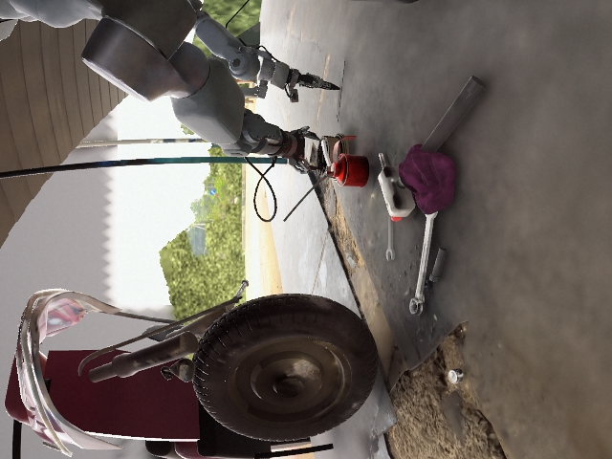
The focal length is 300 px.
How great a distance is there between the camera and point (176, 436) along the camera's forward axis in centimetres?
62.5

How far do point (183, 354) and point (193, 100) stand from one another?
0.387m

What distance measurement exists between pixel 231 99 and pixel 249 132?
114mm

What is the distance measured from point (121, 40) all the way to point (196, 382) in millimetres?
609

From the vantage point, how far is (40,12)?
0.627 ft

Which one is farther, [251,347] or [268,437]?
[268,437]

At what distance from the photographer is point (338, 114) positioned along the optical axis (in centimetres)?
92.8

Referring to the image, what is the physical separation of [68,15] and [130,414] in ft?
2.843

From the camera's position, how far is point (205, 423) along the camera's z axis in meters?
0.687

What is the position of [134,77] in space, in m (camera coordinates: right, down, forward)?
(-0.163, -0.144, 0.231)

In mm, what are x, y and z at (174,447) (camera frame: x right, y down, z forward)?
(-568, 939, 989)

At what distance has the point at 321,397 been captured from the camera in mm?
654

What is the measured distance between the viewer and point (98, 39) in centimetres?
19.3

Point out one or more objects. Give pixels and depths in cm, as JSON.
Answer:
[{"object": "dark grey bar", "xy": [472, 83], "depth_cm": 33.8}, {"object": "silver combination spanner", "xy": [416, 298], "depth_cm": 50.2}, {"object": "dark green pole", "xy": [172, 159], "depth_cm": 162.4}, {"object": "red oil can", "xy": [353, 167], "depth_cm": 71.9}, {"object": "purple rag", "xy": [424, 174], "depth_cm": 46.2}]

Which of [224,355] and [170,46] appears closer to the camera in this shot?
[170,46]

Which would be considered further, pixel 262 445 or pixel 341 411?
pixel 262 445

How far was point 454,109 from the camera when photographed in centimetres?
38.1

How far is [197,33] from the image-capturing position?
77.5 cm
